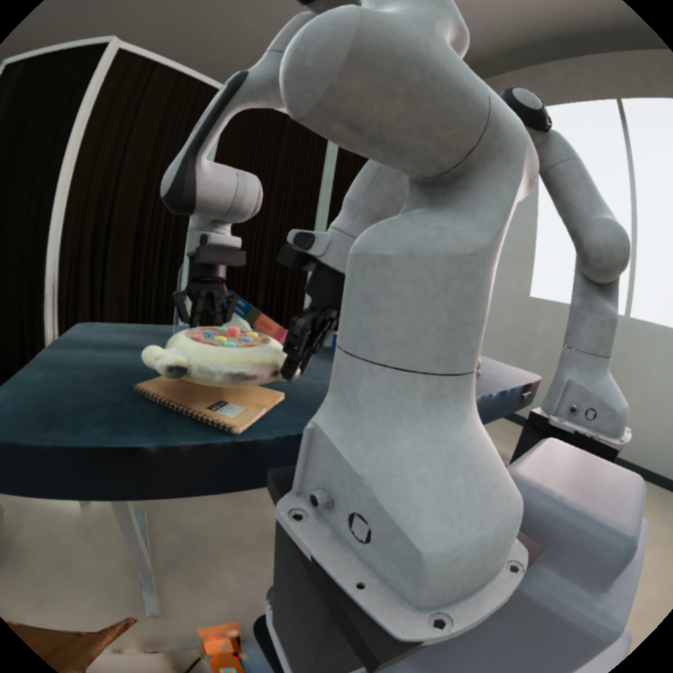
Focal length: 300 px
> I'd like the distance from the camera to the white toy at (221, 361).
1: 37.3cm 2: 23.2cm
1: 37.3cm
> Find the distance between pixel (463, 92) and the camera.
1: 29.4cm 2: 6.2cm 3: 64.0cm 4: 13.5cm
4: 13.5cm
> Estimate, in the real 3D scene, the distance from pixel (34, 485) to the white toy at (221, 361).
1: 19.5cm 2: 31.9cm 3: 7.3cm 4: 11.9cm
2: 31.9cm
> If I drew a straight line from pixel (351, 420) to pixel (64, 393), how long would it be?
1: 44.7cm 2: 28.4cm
1: 44.7cm
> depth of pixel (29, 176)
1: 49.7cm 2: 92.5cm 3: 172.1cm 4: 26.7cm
1: 49.7cm
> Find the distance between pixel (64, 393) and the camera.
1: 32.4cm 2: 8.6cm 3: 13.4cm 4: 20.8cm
1: 32.4cm
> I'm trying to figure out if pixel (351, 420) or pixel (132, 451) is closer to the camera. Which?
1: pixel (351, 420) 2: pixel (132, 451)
1: pixel (351, 420)
